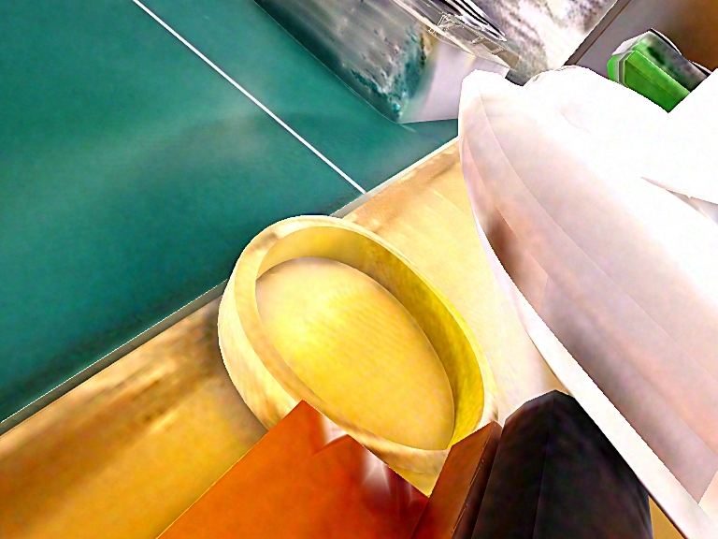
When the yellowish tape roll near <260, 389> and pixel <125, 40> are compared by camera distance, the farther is pixel <125, 40>.
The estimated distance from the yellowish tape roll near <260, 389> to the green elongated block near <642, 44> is 73.5 cm.
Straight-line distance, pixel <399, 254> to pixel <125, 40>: 17.3 cm.
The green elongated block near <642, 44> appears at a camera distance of 57.9 cm.
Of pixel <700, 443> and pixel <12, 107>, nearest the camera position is pixel <700, 443>.
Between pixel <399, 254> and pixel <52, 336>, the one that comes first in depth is pixel <52, 336>.
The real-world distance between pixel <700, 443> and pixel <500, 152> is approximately 5.0 cm.
